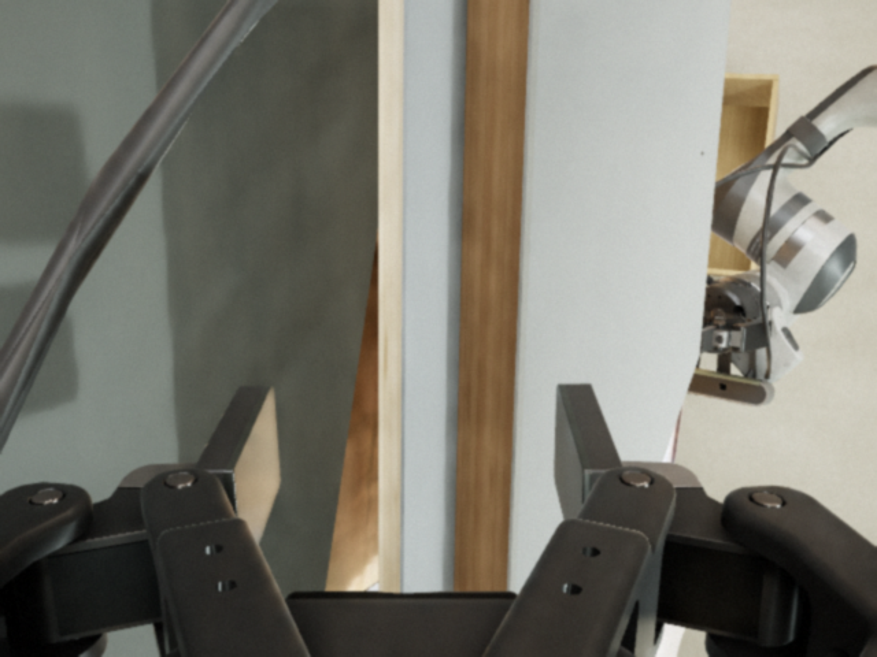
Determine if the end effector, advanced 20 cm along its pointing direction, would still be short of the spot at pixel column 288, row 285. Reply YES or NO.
NO
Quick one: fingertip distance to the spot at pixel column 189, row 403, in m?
0.07 m
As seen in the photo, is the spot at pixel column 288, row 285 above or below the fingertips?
above
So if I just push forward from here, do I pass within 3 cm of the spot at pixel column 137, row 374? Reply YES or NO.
NO
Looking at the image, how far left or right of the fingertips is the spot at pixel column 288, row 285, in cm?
left: 4 cm
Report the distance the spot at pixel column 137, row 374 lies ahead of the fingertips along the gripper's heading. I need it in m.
0.02 m
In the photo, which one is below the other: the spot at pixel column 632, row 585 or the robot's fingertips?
the spot at pixel column 632, row 585
